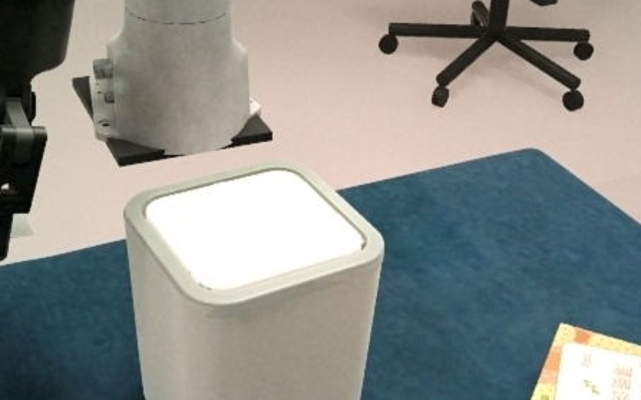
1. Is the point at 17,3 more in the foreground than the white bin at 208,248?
yep
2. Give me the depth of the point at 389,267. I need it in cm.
96.7
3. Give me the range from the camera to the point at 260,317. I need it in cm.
65.5
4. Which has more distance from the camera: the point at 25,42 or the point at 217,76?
point at 217,76
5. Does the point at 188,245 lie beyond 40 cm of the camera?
yep
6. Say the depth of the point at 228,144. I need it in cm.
114.2
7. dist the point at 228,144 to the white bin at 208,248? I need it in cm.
46.8
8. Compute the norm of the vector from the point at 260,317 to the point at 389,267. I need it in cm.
32.8
